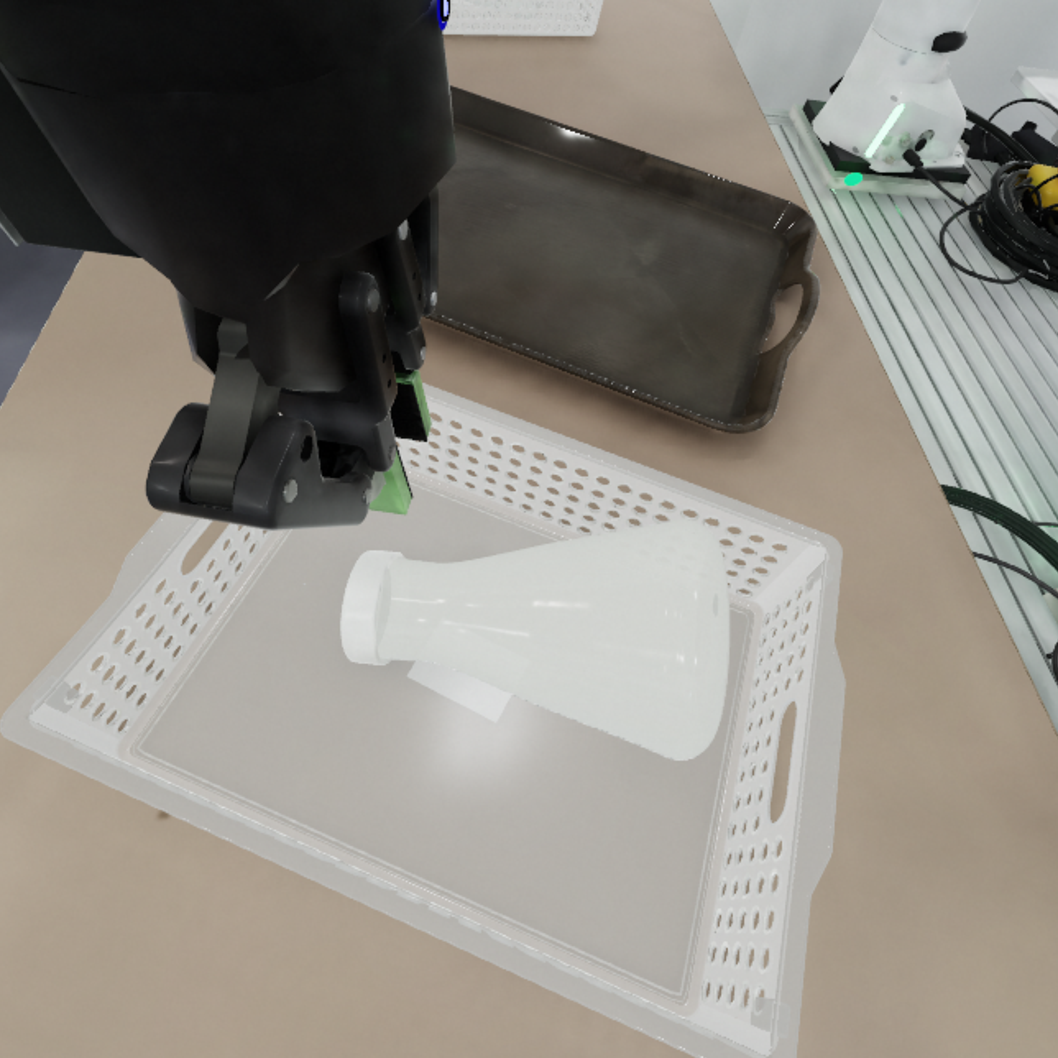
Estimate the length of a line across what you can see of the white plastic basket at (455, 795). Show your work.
Physical size ≈ 29.9 cm
Edge pixels: (159, 517), (834, 829)
Size in the image = √((834 − 159)² + (829 − 517)²) = 744 px
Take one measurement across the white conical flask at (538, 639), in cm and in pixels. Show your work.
Physical size ≈ 15.3 cm
Edge pixels: (376, 639), (729, 639)
Size in the image = 729 − 376 = 353 px
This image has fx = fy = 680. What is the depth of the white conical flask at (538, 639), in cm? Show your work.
Distance from the camera = focal length × physical size ÷ size in the image = 680 × 15.3 ÷ 353 = 29.5 cm
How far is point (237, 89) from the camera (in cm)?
9.5
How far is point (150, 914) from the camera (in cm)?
27.1
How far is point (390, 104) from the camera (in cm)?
10.9
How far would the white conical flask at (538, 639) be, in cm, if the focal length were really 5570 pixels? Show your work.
Distance from the camera = focal length × physical size ÷ size in the image = 5570 × 15.3 ÷ 353 = 241.4 cm
